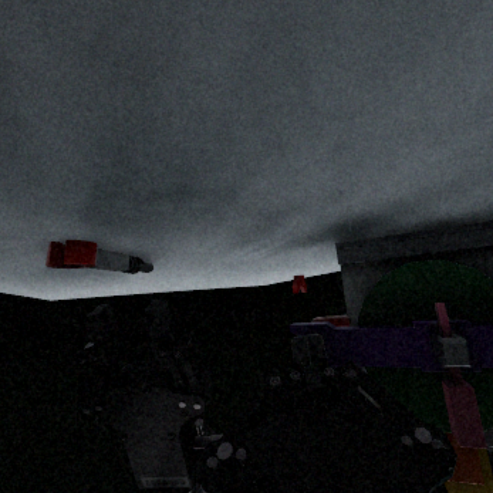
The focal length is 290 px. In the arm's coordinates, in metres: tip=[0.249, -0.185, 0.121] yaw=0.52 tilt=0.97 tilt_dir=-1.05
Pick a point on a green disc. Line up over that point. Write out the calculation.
Green disc: at (385, 307)
Spot straight below the gripper: (295, 235)
Error right in the image ≈ 0.050 m
Error up in the image ≈ -0.002 m
Image right, in the arm's axes = (cos(yaw), sin(yaw)) = (cos(0.52), sin(0.52)) = (0.868, 0.497)
Image up, in the arm's axes = (-sin(yaw), cos(yaw)) = (-0.497, 0.868)
Move = error right * image right + error up * image up = 0.050 * (0.868, 0.497) + (-0.002) * (-0.497, 0.868) = (0.044, 0.023) m
New position = tip + move = (0.249, -0.185) + (0.044, 0.023) = (0.293, -0.162) m
Length of the move = sqrt(0.044^2 + 0.023^2) = 0.050 m
Lined up before moving (within 0.02 m)? 0.050 >= 0.02, so no
